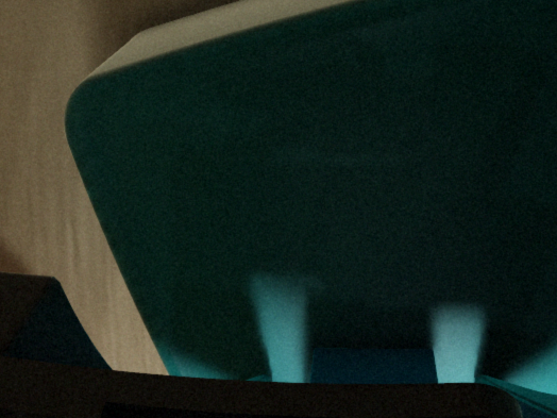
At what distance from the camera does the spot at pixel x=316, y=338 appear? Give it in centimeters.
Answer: 15.5 centimeters from the camera.
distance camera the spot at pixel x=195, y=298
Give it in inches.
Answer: I'd say 6.1 inches.
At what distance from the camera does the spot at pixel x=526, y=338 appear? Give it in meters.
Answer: Around 0.148 meters.
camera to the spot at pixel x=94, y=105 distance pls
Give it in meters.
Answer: 0.137 meters or so.
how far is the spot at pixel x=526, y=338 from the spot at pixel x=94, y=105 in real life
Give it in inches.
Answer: Looks like 4.6 inches.
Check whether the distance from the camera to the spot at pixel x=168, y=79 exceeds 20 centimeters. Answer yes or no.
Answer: no
